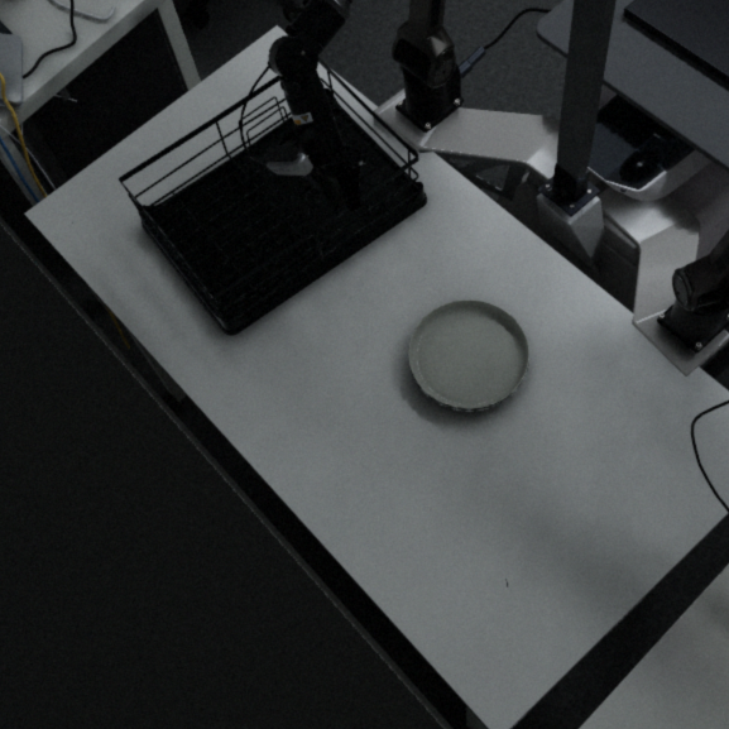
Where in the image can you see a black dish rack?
[167,150]

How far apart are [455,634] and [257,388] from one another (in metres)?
0.488

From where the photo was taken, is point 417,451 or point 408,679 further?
point 408,679

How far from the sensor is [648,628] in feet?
6.742

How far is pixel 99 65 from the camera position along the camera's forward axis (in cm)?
209.4

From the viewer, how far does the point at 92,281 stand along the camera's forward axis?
1.661 meters

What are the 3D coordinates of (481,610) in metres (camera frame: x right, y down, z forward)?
(0.164, 0.344, 1.364)

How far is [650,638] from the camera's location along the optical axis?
6.712 feet

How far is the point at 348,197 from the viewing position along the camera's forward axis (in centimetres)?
143.7

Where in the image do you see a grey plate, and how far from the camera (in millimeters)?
(483, 346), 1524 millimeters

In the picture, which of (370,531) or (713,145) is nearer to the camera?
(370,531)

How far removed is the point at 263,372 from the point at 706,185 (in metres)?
0.835

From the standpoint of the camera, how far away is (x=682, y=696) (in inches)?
50.84

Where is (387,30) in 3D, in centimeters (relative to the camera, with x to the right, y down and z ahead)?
(6.5, -96.3, 283.2)

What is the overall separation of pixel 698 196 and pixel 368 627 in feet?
3.623

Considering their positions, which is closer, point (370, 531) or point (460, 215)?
point (370, 531)

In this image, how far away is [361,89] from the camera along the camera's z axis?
2749mm

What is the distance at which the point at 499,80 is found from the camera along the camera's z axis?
2715mm

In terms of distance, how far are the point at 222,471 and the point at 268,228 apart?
743 millimetres
